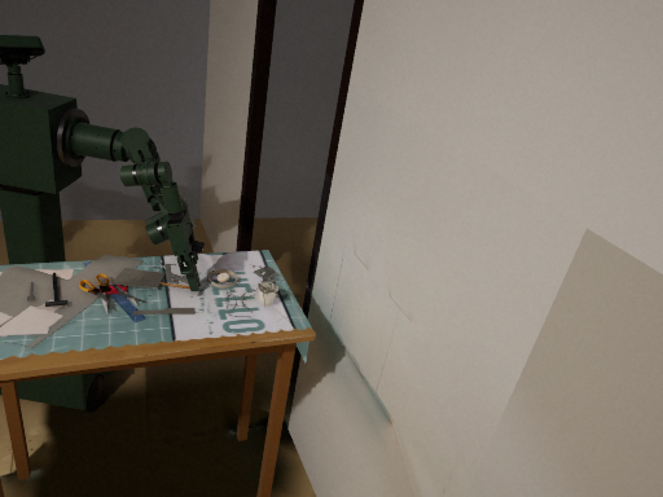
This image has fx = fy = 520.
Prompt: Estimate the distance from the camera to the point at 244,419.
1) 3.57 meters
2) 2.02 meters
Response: 2

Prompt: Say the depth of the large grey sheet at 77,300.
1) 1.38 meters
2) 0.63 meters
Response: 1

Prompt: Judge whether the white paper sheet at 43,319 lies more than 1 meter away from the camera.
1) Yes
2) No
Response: 1

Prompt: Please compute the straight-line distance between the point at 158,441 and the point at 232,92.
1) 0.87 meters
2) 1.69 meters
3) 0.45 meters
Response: 2

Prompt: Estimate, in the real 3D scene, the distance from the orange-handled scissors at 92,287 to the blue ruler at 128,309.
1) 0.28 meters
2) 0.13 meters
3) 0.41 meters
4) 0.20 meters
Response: 2

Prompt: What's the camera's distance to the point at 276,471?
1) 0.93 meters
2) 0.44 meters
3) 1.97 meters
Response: 3

